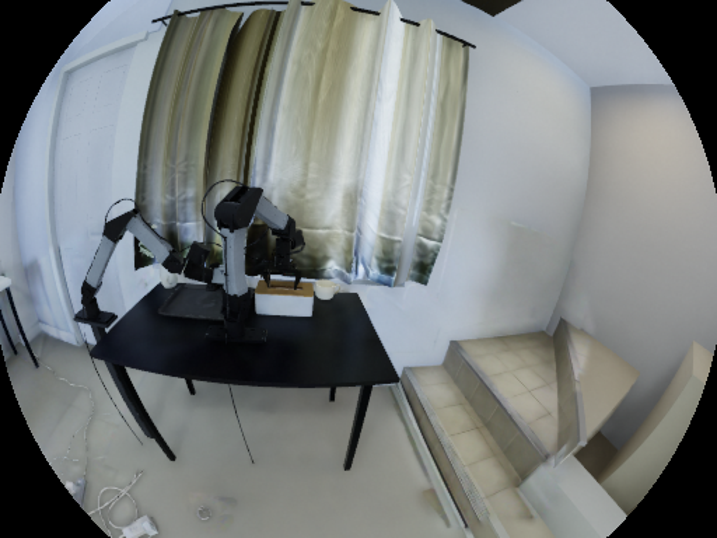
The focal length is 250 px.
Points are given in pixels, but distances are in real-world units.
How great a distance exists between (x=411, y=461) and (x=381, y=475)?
0.180 m

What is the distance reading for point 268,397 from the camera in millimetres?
1317

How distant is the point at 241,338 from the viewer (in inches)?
27.29

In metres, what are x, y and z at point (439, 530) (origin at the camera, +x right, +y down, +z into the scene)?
(0.349, 1.130, 0.626)

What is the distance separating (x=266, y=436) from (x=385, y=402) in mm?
747

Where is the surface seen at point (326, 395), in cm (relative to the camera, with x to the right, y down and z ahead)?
(-19.5, 78.6, 142.1)

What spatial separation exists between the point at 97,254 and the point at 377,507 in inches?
57.85

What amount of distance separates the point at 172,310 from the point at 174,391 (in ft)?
2.648

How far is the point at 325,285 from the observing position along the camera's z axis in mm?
1144

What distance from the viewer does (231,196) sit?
1.973 feet

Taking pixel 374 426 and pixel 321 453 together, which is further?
pixel 374 426

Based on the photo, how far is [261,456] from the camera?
3.049 feet

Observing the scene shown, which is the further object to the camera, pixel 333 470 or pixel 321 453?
pixel 321 453

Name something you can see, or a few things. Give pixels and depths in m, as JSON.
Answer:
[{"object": "white tissue box", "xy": [290, 303], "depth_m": 0.899}]

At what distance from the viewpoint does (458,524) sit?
0.640 metres

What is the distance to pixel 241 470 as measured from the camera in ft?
2.699

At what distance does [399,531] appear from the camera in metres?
0.634

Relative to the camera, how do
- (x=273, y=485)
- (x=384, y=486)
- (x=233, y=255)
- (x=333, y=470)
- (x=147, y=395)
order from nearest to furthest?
(x=233, y=255), (x=273, y=485), (x=384, y=486), (x=333, y=470), (x=147, y=395)
